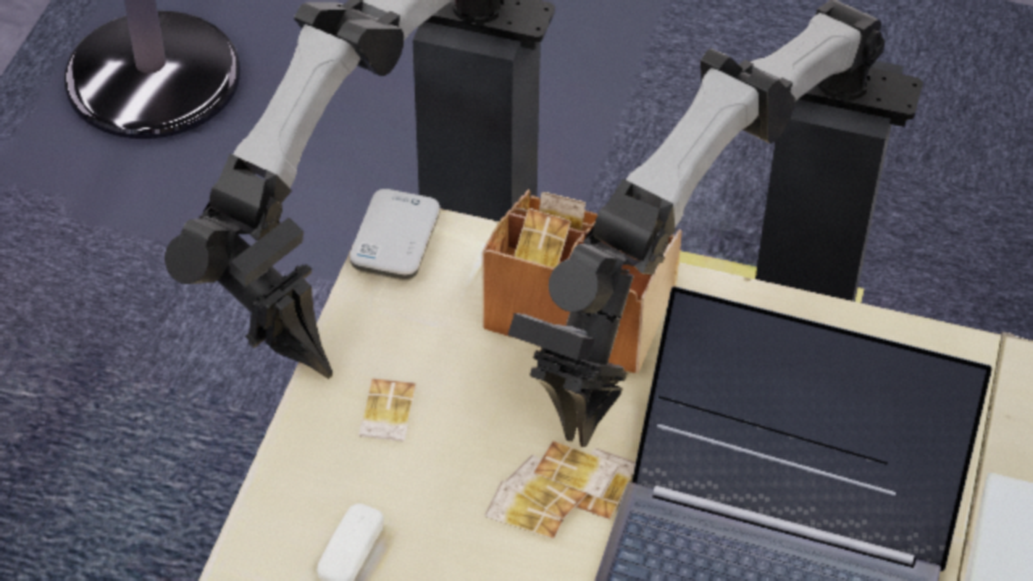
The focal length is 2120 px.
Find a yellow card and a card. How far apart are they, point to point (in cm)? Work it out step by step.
Yellow card: pixel (578, 476), depth ≈ 240.4 cm
Card: pixel (523, 517), depth ≈ 237.3 cm
Difference across the image ≈ 7.6 cm
Depth difference = 240.4 − 237.3 = 3.1 cm
Straight-line distance = √(difference across the image² + depth difference²) = √(7.6² + 3.1²) = 8.2 cm
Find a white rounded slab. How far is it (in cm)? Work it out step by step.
Location: (397, 249)
Edges: (363, 222), (427, 246)
Size in pixels = √((427 − 363)² + (246 − 222)²) = 68 px
Physical size ≈ 8.8 cm
Distance = focal length × physical size / size in pixels = 2120 × 8.8 / 68 = 274.4 cm
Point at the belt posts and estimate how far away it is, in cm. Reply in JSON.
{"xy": [200, 73], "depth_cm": 384.4}
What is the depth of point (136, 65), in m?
3.840
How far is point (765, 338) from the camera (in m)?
2.346
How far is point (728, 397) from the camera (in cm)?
236.0
